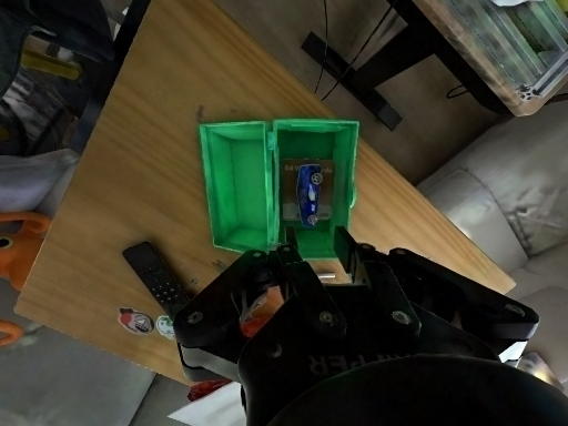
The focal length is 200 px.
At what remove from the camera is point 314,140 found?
0.236 metres

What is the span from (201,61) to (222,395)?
37.5 cm

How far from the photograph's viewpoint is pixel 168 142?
0.232m

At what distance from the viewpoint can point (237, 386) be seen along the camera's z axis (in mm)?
232

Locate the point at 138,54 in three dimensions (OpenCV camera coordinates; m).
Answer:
(-0.149, -0.161, 0.204)

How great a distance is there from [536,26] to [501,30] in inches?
2.83

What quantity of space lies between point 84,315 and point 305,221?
37.7 centimetres

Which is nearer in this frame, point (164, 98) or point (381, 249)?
point (164, 98)

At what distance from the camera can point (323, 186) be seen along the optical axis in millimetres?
227

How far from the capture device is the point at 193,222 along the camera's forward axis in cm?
26.6

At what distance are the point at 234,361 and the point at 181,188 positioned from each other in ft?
0.754

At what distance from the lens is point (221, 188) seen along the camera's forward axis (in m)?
0.237

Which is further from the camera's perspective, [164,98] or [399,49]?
[399,49]

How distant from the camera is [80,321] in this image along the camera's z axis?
313 millimetres

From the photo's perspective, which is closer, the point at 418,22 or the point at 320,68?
the point at 418,22

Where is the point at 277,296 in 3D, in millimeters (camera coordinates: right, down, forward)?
(-9, 130, 311)

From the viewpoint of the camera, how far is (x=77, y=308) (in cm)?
30.5

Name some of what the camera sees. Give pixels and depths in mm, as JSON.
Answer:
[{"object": "black remote", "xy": [143, 265], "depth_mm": 273}]
